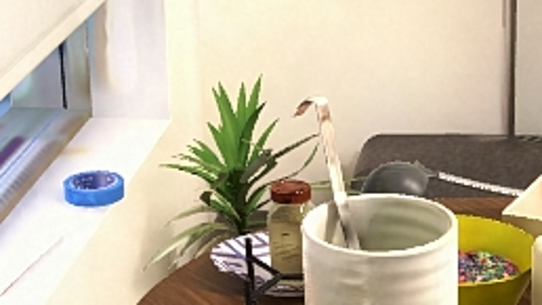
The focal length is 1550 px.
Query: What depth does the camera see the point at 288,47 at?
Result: 2.98 meters.
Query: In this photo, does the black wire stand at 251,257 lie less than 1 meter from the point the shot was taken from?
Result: No.
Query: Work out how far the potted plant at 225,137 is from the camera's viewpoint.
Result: 2.70 meters.
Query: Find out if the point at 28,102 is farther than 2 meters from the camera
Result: Yes.
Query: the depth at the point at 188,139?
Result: 2.93 meters.
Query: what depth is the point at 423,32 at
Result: 2.93 meters.
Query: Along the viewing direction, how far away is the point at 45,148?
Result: 2.61 meters.
